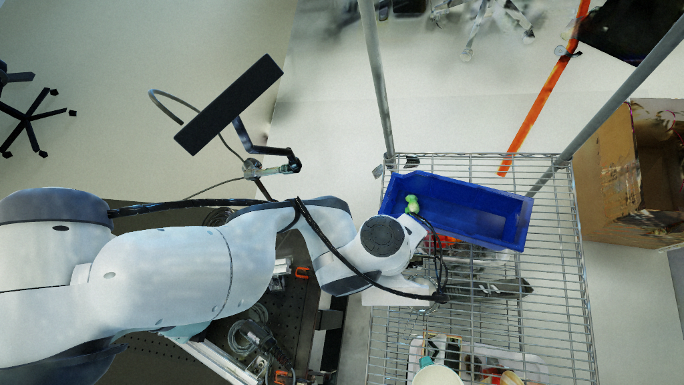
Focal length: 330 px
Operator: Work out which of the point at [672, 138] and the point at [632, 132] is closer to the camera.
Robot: the point at [632, 132]
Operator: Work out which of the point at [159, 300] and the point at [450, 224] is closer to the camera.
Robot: the point at [159, 300]
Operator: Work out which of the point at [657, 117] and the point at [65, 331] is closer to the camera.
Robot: the point at [65, 331]
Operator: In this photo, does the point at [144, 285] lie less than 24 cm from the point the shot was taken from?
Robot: no
